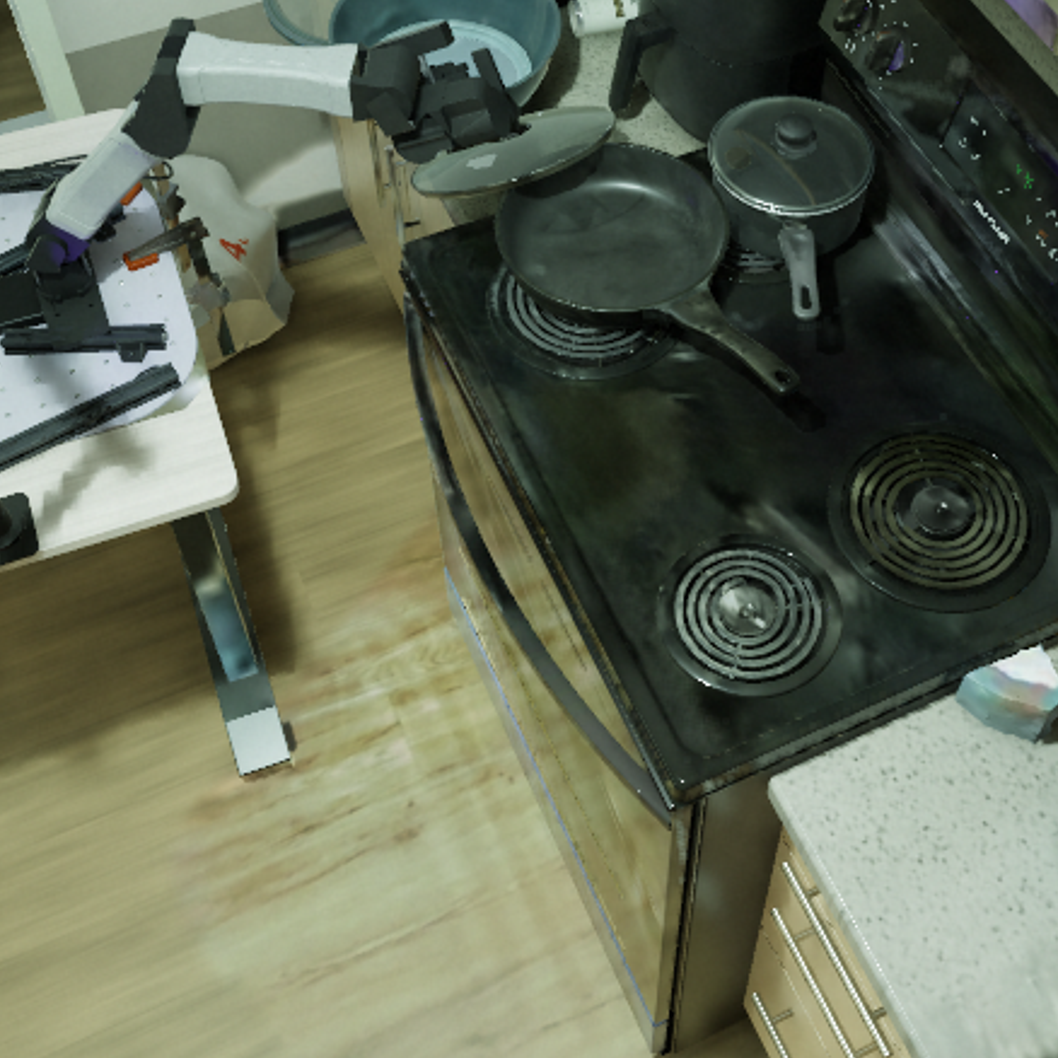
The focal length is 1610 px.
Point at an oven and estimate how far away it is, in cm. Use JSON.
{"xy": [561, 694], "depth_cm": 164.3}
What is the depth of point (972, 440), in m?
1.77
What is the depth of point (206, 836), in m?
2.38
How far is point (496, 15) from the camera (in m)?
2.19
